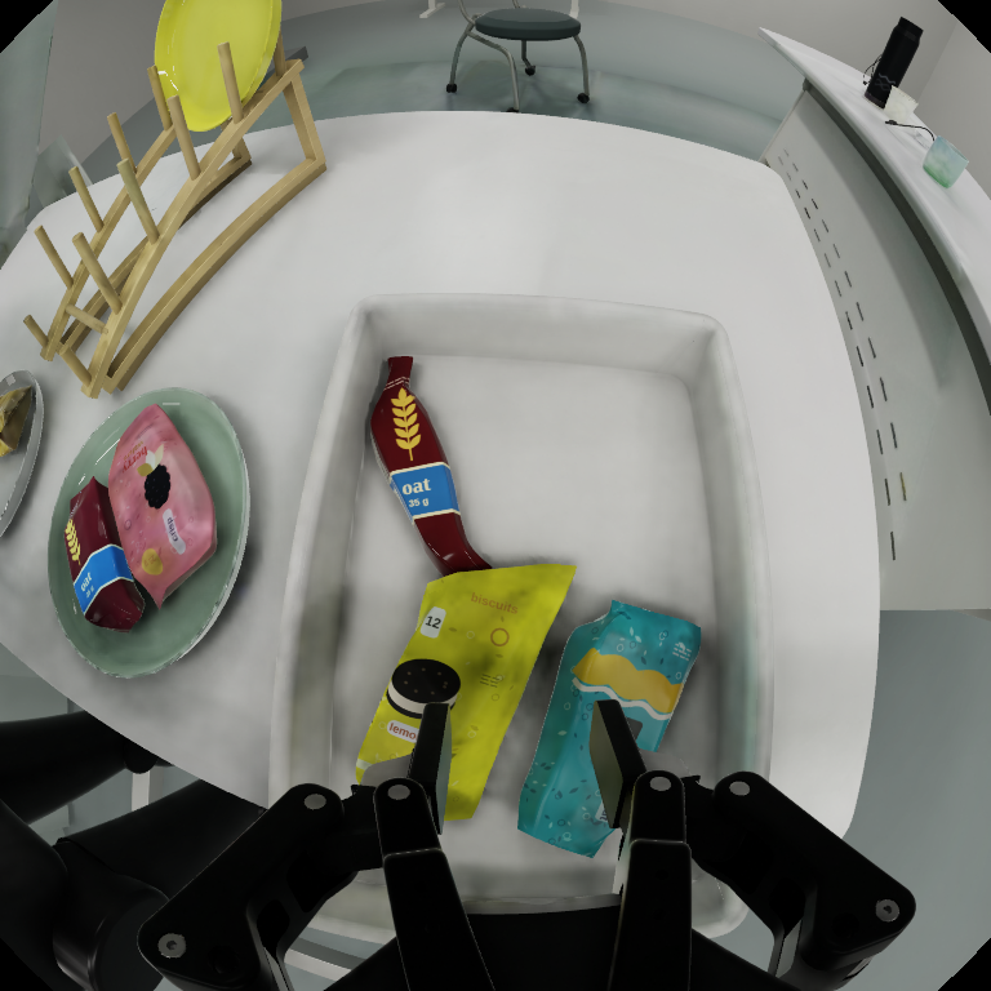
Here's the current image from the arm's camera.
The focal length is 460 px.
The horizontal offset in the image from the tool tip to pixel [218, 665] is 15.8 cm left.
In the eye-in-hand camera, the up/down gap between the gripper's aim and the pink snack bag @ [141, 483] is 6.7 cm up.
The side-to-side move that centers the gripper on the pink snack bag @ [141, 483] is 21.2 cm left.
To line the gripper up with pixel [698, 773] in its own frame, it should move 9.0 cm right and 6.9 cm down.
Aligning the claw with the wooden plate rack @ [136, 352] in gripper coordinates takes 28.0 cm left and 16.0 cm up.
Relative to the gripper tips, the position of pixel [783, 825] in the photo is lower.
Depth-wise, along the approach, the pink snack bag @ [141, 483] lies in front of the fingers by 8.6 cm.
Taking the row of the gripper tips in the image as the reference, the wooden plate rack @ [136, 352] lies above it.
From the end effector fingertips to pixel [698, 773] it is 11.9 cm.
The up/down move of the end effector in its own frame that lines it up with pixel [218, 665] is 3.0 cm down.
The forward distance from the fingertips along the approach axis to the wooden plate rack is 15.2 cm.
